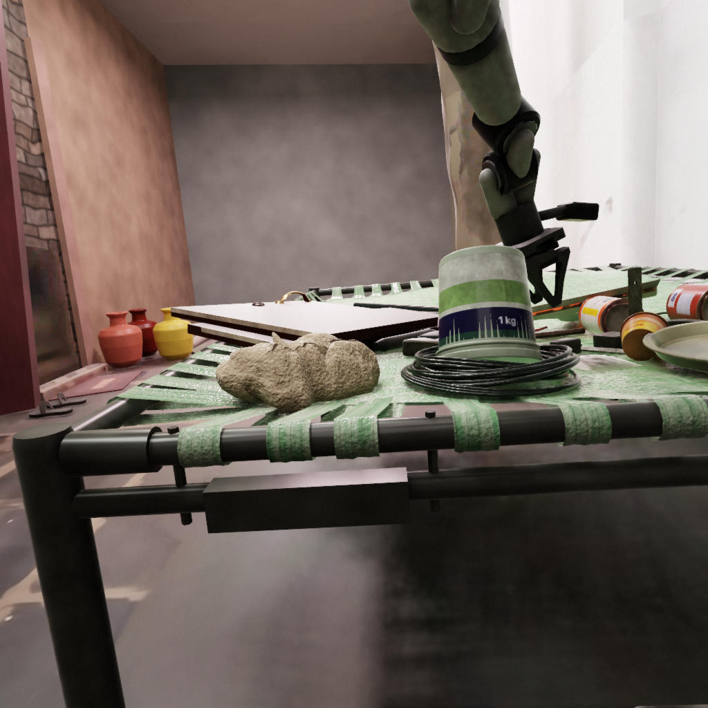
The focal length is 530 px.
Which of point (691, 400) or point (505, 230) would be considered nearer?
point (691, 400)

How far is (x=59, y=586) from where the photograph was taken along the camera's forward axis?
39.6 centimetres

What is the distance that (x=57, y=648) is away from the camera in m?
0.408

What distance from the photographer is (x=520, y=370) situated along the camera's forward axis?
1.646 ft

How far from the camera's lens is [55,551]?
39.1 cm

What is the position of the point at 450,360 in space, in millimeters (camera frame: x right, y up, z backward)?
(97, -7, -534)

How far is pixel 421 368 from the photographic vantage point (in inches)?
22.45

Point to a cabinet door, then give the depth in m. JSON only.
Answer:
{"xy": [371, 324], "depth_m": 0.857}

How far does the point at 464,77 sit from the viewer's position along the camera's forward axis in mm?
536

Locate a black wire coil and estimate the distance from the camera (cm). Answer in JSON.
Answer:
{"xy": [444, 375], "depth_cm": 52.8}

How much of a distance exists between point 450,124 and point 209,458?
223.0cm

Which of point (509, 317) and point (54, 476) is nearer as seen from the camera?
point (54, 476)

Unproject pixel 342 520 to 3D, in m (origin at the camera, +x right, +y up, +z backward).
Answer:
(-0.008, -0.112, -0.358)

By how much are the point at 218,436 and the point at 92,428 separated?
136mm

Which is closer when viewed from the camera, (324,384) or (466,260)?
(324,384)

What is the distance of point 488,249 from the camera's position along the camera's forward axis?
56.0cm

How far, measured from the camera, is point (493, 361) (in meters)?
0.518

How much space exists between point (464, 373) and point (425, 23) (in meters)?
0.317

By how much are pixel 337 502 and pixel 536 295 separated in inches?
21.52
